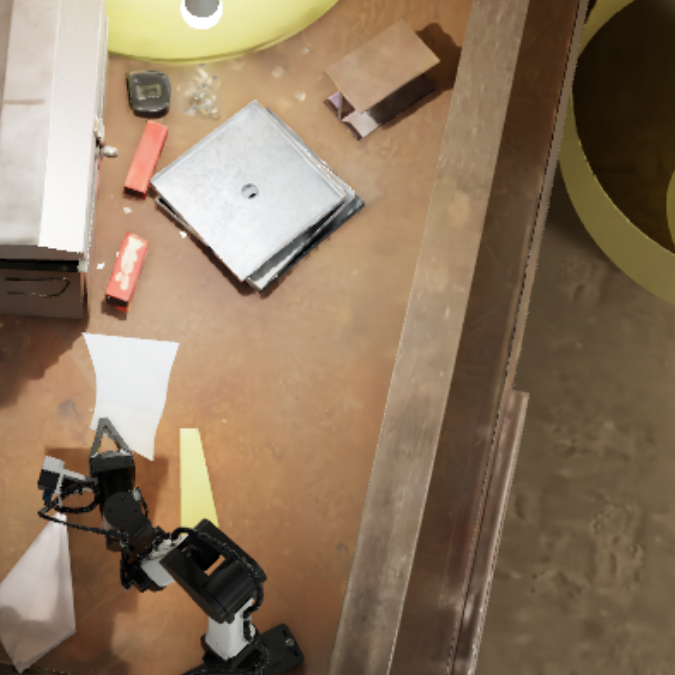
<question>What depth does the camera see the spot at (345, 670) at (centimeters)? Leave out the unit.</question>
<answer>416</answer>
<question>If you stretched a string from the silver metal plate near (254, 242) straight to the rusty girder offcut near (381, 76), how long would it be (centimeters)? Leave out the unit.</question>
<answer>35</answer>
<question>How far is the yellow strip near (201, 504) from me, looking through this camera (centimeters)? Leave out the unit.</question>
<answer>434</answer>
<question>Is the camera more than 800 centimetres away from the metal tool box near (45, 215)?</question>
<answer>no</answer>
<question>If you stretched a string from the spot at (393, 148) straight to the metal tool box near (45, 215), how long would it be (centimeters)? Leave out the unit.</question>
<answer>68</answer>
<question>Could you check if the silver metal plate near (254, 242) is closer to the camera than 700 centimetres?</question>
<answer>yes</answer>
<question>Could you check which is nearer to the camera, the pinkish-grey offcut near (40, 598) or the spot at (511, 591)?</question>
<answer>pinkish-grey offcut near (40, 598)</answer>
<question>Report the depth value at the white curved sheet near (127, 377). (in centimeters) Leave out the unit.</question>
<answer>423</answer>
